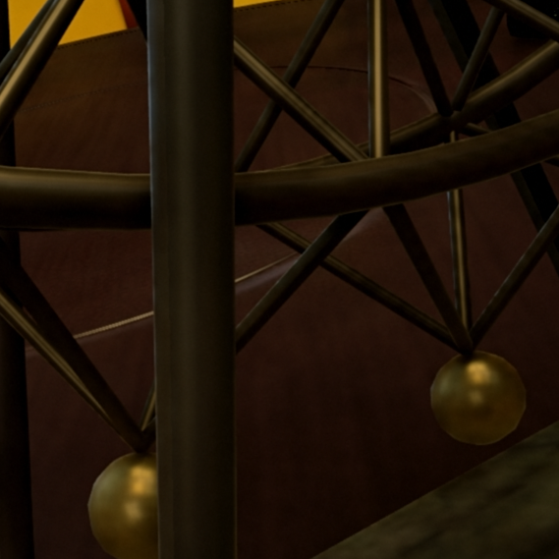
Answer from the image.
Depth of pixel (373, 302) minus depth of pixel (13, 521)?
Depth-wise, pixel (373, 302) exceeds pixel (13, 521) by 20.7 centimeters.
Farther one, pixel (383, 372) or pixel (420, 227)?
Seen from the camera, of pixel (383, 372) and pixel (420, 227) the further one is pixel (420, 227).
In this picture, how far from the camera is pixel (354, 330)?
The depth of pixel (354, 330) is 32.5 centimeters.
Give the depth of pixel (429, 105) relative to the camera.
The photo places pixel (429, 105) at a depth of 56.7 centimeters.
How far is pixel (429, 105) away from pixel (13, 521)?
The straight-line distance between pixel (429, 105) and pixel (13, 521) is 47.7 centimeters.
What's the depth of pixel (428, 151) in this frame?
In this image, the depth of pixel (428, 151) is roughly 9.5 centimeters.
